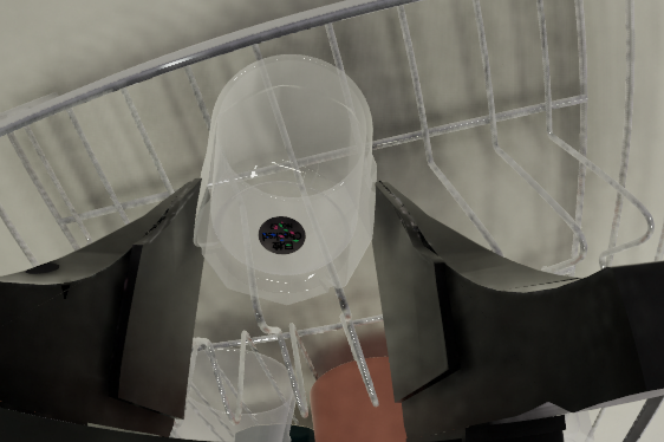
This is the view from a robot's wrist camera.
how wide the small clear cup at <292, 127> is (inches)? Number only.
2.0
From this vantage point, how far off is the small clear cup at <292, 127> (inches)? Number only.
4.8
